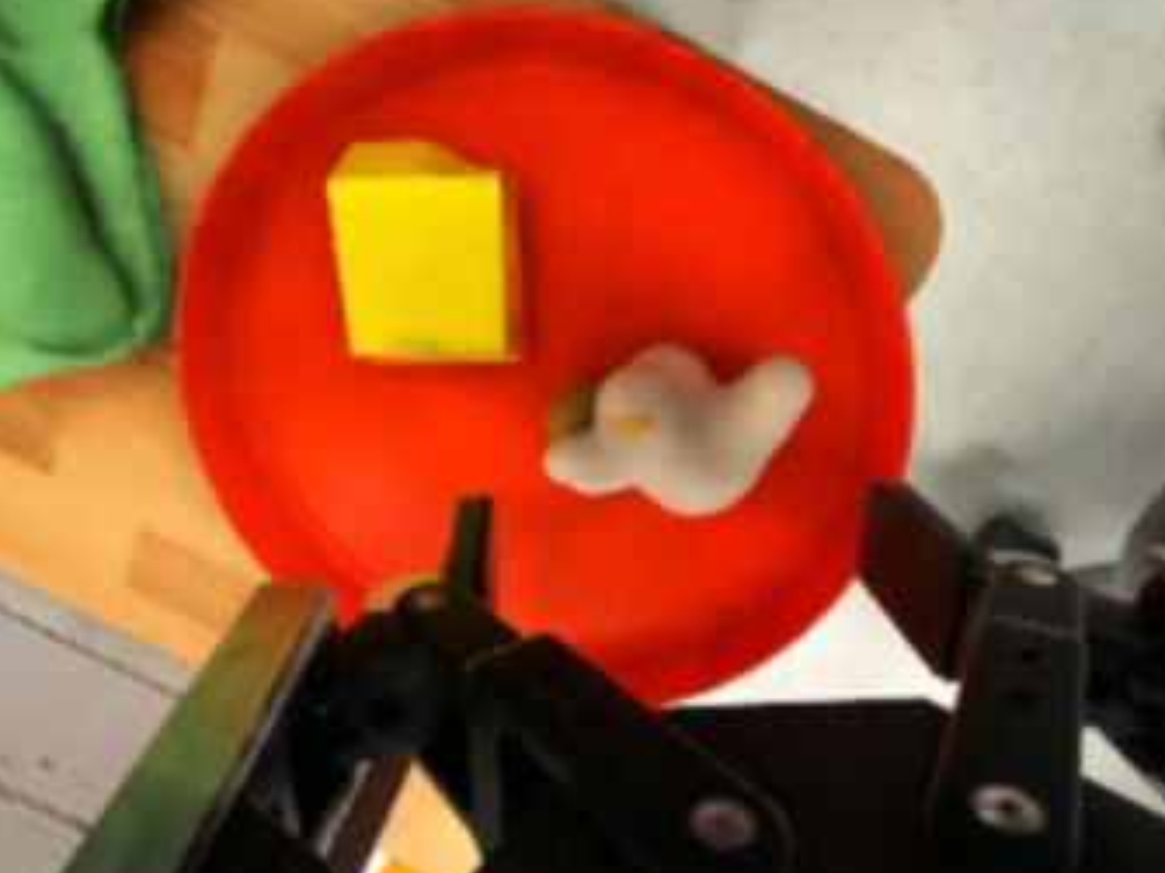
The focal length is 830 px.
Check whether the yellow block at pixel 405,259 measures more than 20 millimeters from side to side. Yes.
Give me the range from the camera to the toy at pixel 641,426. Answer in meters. 0.181
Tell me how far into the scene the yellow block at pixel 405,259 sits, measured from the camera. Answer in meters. 0.191
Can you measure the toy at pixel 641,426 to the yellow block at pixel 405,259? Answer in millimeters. 67
